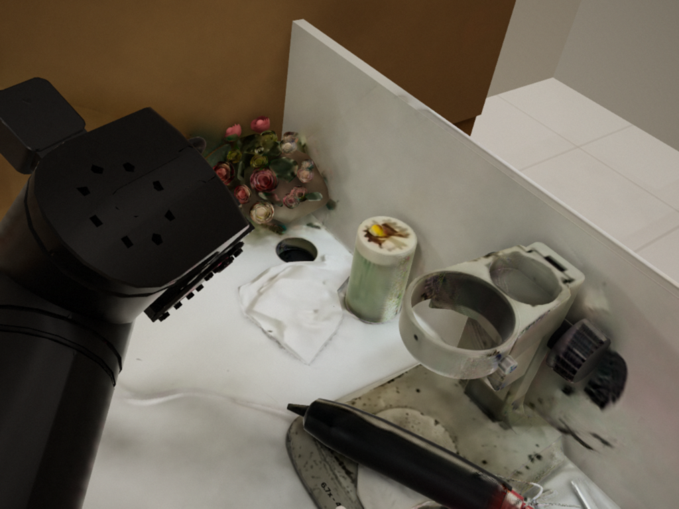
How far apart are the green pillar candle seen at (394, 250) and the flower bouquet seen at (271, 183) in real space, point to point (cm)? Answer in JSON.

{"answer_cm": 18.6}

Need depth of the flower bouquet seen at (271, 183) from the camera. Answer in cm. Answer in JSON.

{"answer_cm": 85.0}

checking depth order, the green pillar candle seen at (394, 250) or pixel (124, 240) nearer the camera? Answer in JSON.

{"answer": "pixel (124, 240)"}

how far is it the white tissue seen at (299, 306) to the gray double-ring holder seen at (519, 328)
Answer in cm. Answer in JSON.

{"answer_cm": 32.0}

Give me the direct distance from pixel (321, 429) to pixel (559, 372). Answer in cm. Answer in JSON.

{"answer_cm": 22.1}

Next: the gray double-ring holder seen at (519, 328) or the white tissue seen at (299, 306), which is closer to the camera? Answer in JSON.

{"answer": "gray double-ring holder"}

